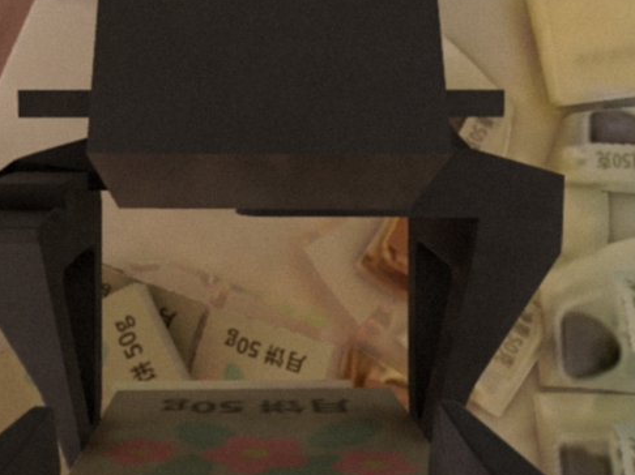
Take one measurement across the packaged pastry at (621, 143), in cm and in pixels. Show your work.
True size ≈ 6.8 cm
Opposite edges: (617, 191), (625, 108)
Apparent size = √((625 - 617)² + (191 - 108)²) = 83 px
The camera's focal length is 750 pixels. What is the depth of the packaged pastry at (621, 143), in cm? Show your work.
Distance from the camera = focal length × true size / apparent size = 750 × 6.8 / 83 = 61.4 cm
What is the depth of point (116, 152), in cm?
8.6
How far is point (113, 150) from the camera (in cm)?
8.6
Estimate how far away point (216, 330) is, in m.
0.502
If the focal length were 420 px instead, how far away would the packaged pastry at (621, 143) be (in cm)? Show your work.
Distance from the camera = focal length × true size / apparent size = 420 × 6.8 / 83 = 34.4 cm
